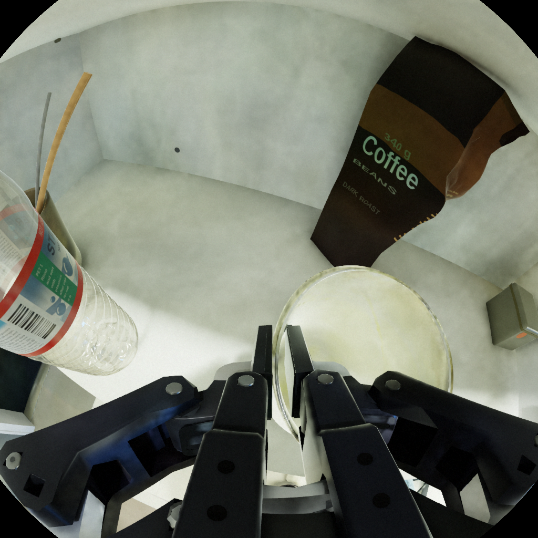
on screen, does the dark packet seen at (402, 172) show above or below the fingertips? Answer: The dark packet seen at (402, 172) appears above the fingertips in the 2D image.
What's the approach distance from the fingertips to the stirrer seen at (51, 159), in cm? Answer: Estimated 2.1 centimeters.
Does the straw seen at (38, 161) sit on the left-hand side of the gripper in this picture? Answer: Yes.
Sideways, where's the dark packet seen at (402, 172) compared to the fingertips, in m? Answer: Around 0.090 meters to the right.
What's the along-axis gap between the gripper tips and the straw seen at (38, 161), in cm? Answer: 3.8 centimeters along the approach axis.
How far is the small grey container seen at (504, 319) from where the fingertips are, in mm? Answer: My estimate: 323 millimeters.
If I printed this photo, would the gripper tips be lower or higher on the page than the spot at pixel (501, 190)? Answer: In the photo, the gripper tips appear lower than the spot at pixel (501, 190).
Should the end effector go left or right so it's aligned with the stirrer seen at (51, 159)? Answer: Left, judging by the image.
